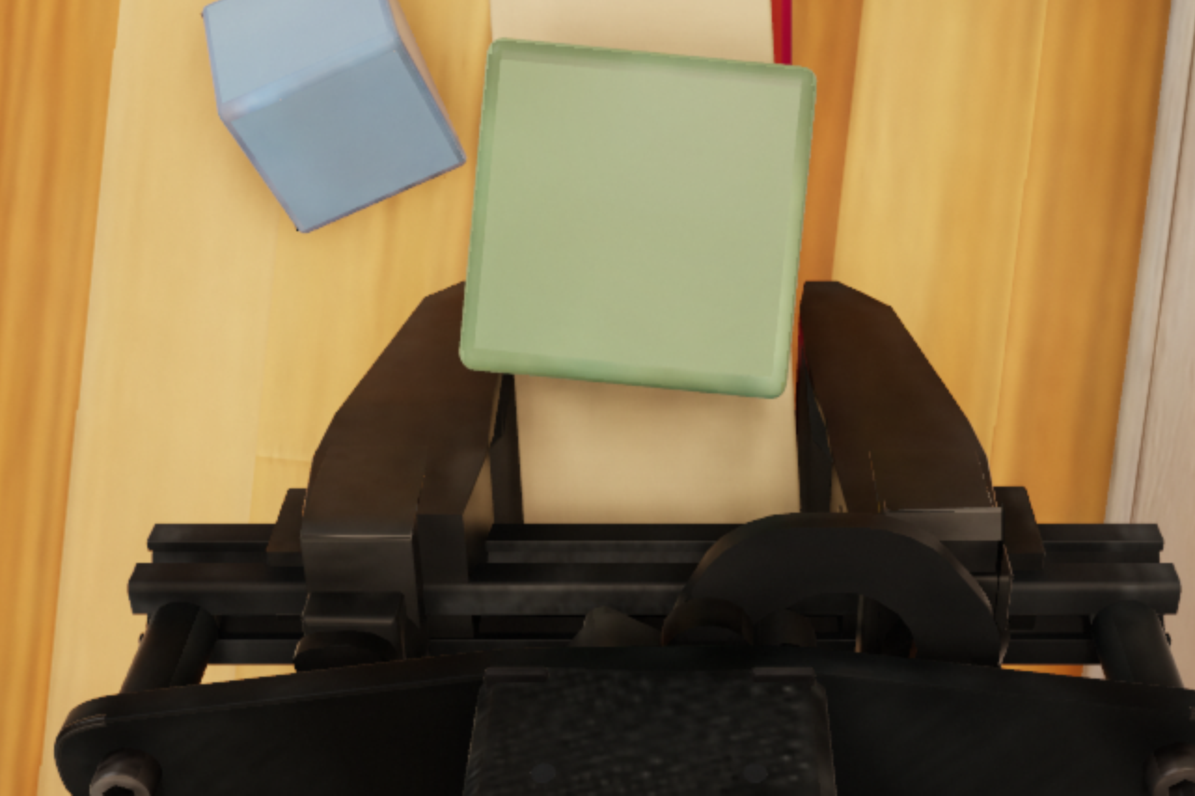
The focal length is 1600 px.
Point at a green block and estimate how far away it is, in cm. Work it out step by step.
Position in the image: (621, 222)
Opposite edges: (621, 383), (653, 52)
Size in pixels = sqrt((653 - 621)^2 + (383 - 52)^2) = 333 px
Physical size ≈ 2.9 cm
Distance = focal length * physical size / size in pixels = 1600 * 2.9 / 333 = 13.9 cm
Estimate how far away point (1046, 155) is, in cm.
25.9
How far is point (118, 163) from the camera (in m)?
0.258
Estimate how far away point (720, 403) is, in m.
0.167
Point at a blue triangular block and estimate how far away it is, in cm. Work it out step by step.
Position in the image: (355, 112)
Opposite edges: (229, 131), (419, 48)
Size in pixels = sqrt((419 - 229)^2 + (131 - 48)^2) = 207 px
Physical size ≈ 3.1 cm
Distance = focal length * physical size / size in pixels = 1600 * 3.1 / 207 = 24.0 cm
